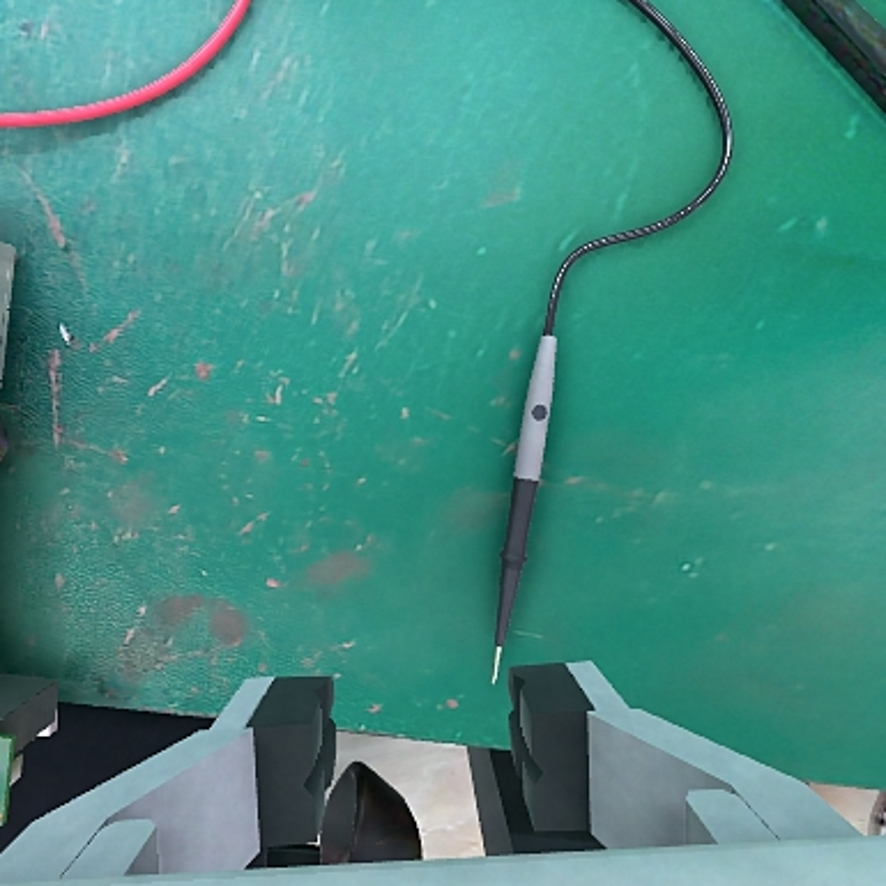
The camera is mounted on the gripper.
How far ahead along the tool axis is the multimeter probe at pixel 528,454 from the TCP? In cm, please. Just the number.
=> 8.9
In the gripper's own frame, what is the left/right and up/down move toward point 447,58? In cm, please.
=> right by 1.1 / up by 19.3
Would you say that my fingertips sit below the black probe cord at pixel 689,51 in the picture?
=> yes
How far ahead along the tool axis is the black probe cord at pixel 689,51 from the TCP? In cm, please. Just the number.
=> 9.5
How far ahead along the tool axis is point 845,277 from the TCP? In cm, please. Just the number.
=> 10.0
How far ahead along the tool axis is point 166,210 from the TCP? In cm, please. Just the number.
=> 9.8
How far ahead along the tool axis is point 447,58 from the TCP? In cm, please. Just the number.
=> 9.8
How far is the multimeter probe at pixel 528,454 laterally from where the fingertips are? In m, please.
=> right by 0.041
